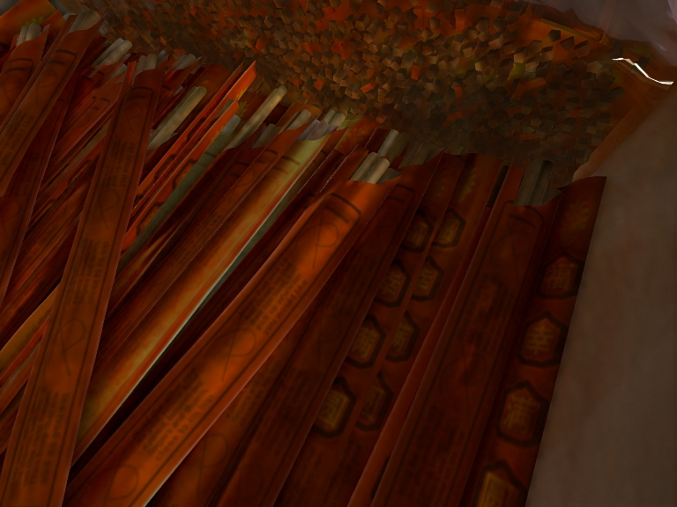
[request] the depth at the chopstick pack seen at [531, 204]? Answer in a sentence.
[reply] The chopstick pack seen at [531, 204] has a depth from the camera of 146mm.
[request] At what distance from the camera does the spot at pixel [97, 260] appear? Answer in a sentence.
[reply] The z-distance from the camera to the spot at pixel [97, 260] is 139mm.
[request] Determine the distance from the spot at pixel [354, 360] to the chopstick pack seen at [531, 204]. Answer in a sentence.
[reply] The straight-line distance between the spot at pixel [354, 360] and the chopstick pack seen at [531, 204] is 98mm.
[request] Can you estimate how far the spot at pixel [296, 371] is from the spot at pixel [242, 329]? Reply in plain English.
[reply] Straight-line distance, the spot at pixel [242, 329] to the spot at pixel [296, 371]: 26mm.
